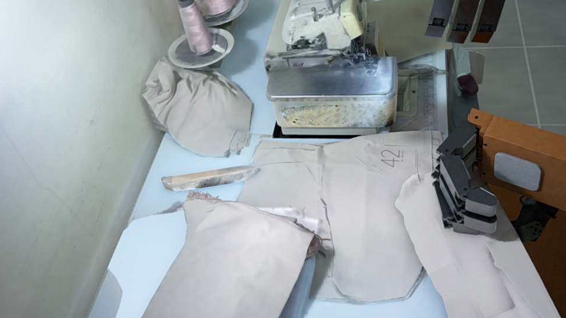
[request] Which is closer: the surface at (518,97), the thin pink thread cone located at (200,34)?
[reply] thin pink thread cone located at (200,34)
[request] Which is closer: the surface at (235,250), the surface at (387,156)?
[reply] surface at (235,250)
[request] Which is closer: the surface at (312,216), the surface at (529,32)?
[reply] surface at (312,216)
